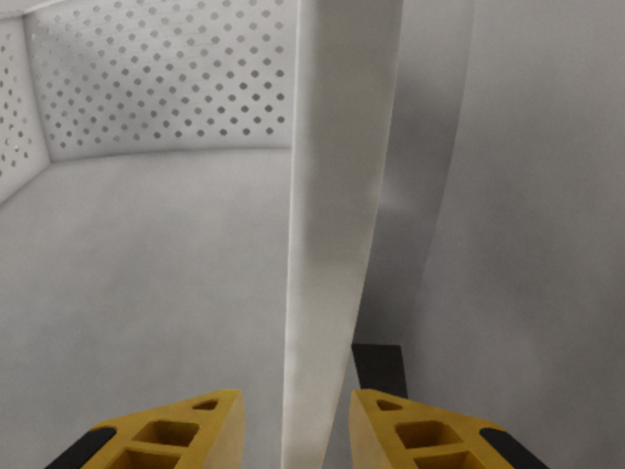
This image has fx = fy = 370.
which direction should the robot hand go, and how much, to face point x=621, y=49 straight on
No need to be exact. Answer in a sentence. -> Getting the TCP in line with point x=621, y=49 takes 0.30 m to the right and 0.17 m up.
Compute the distance between the fingertips and the white perforated basket at pixel x=47, y=323. No need to be exact. Answer in a sentence. -> Distance from the claw tips to the white perforated basket at pixel x=47, y=323 is estimated at 0.16 m.
Check whether the end effector's approach axis comes within 0.013 m of point x=265, y=244. -> nope
How far must you still advance to be level with point x=45, y=308? No need to be exact. Answer in a sentence. -> The fingertips would come level with point x=45, y=308 after a forward move of 0.09 m.
How far must the jaws travel forward to reach the level of point x=265, y=244? No need to be exact. Answer in a sentence. -> Along where the gripper points, the separation between its tips and point x=265, y=244 is 0.16 m.
How far to go forward till I'm level with point x=621, y=49? No need to be exact. Answer in a sentence. -> The along-axis distance from the fingertips to point x=621, y=49 works out to 0.20 m.
hmm, point x=45, y=308... left of my hand or right? Answer in a sentence. -> Relative to my fingers, point x=45, y=308 is on my left.
